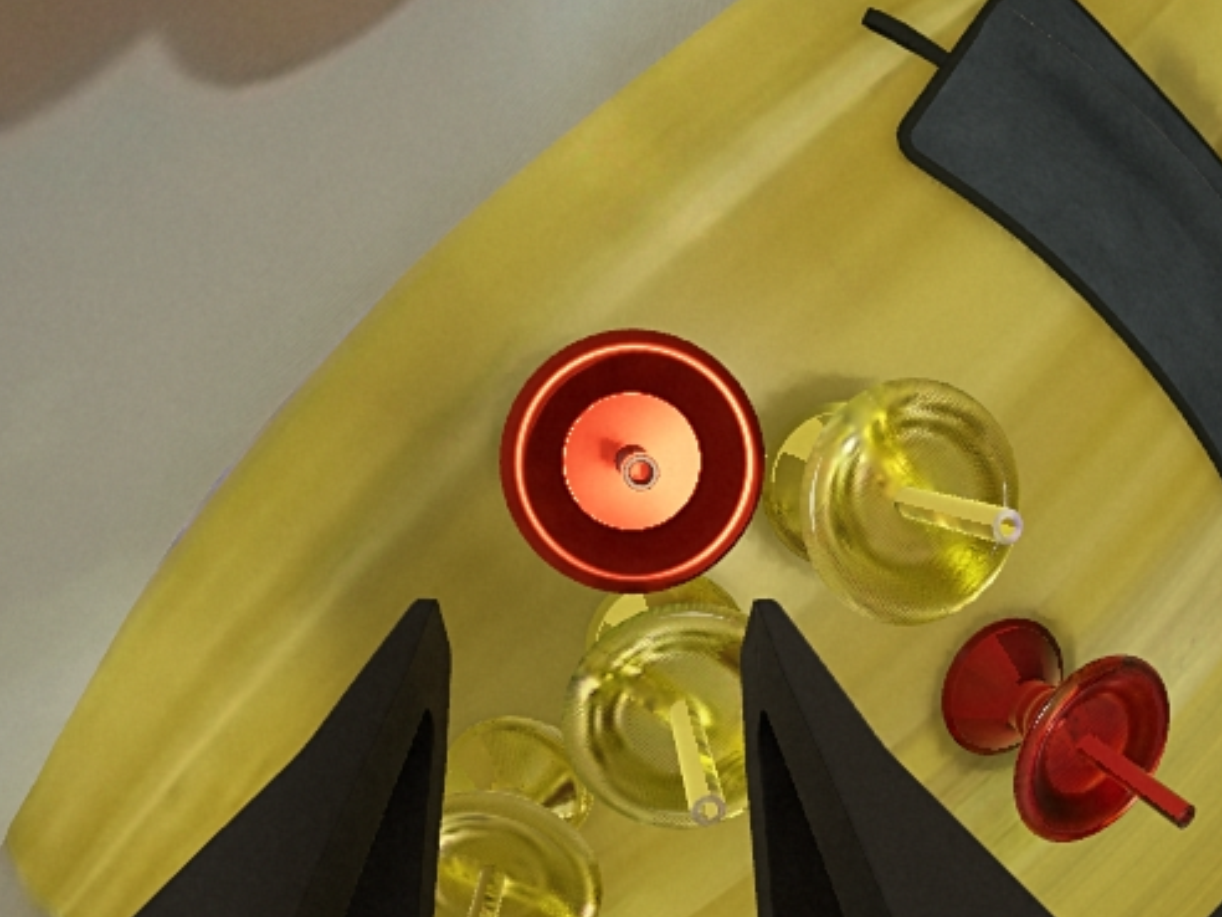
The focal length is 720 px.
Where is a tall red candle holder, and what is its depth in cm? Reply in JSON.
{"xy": [676, 453], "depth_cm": 20.2}
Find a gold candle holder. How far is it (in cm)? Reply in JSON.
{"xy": [838, 478], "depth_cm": 19.9}
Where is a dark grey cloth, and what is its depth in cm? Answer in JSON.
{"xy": [1056, 80], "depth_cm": 23.4}
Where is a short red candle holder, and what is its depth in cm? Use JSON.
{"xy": [997, 692], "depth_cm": 26.1}
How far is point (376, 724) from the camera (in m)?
0.072
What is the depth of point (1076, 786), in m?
0.214
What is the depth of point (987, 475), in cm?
19.8
